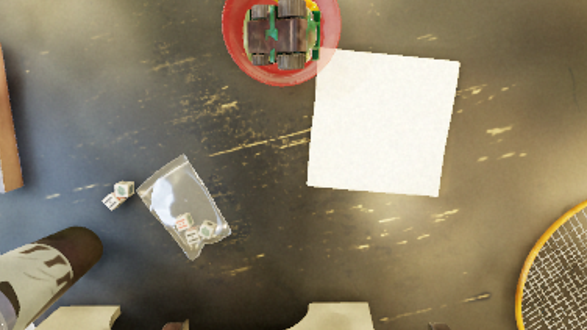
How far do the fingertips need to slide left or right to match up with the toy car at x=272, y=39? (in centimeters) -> left 3.9 cm
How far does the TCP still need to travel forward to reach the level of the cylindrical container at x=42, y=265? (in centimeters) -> around 18.2 cm
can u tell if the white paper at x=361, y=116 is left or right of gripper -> right
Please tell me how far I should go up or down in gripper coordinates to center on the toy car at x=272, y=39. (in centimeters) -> up 13.9 cm
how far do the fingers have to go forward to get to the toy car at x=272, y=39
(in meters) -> around 0.232 m
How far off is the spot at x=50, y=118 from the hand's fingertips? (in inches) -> around 16.5 in
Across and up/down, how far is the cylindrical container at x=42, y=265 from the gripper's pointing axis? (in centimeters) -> left 27.6 cm, then down 8.7 cm
